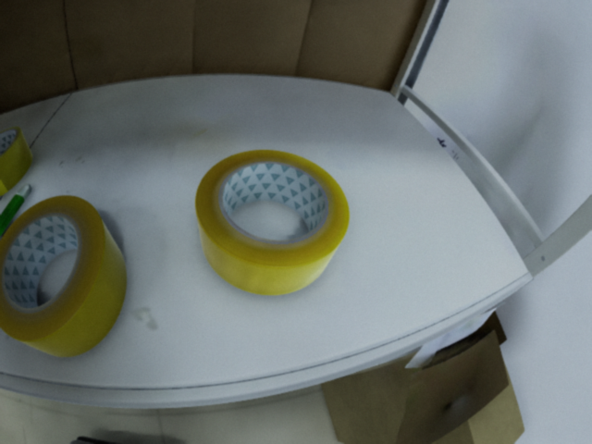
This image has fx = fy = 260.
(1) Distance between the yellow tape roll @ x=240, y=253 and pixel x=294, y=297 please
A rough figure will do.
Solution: 6 cm.
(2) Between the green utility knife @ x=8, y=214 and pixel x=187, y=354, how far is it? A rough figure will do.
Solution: 26 cm.
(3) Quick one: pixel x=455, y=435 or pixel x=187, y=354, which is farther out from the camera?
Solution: Pixel x=455, y=435.
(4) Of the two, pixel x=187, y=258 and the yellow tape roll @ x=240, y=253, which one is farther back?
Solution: Pixel x=187, y=258.
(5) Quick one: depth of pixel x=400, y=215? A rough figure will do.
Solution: 28 cm.
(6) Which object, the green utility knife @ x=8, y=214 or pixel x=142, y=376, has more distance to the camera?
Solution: The green utility knife @ x=8, y=214.
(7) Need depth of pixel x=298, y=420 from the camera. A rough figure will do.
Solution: 86 cm.
